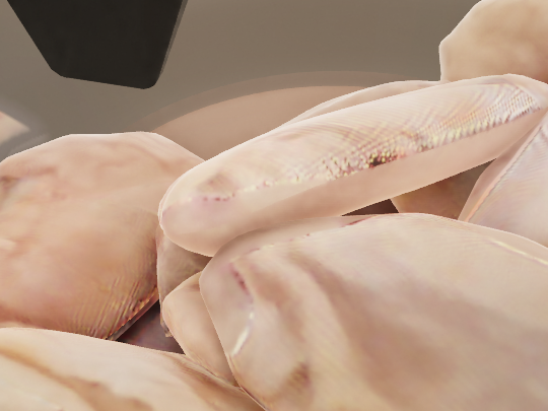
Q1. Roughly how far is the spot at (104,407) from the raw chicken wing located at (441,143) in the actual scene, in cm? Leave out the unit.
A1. 7.8

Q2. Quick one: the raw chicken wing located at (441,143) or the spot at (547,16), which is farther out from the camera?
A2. spot at (547,16)

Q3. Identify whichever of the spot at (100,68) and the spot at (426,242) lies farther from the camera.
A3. spot at (426,242)

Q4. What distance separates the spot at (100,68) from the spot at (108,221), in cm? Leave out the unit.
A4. 8.4

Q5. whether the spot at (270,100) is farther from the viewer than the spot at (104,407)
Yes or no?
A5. Yes

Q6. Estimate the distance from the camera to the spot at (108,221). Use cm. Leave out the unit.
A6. 20.7

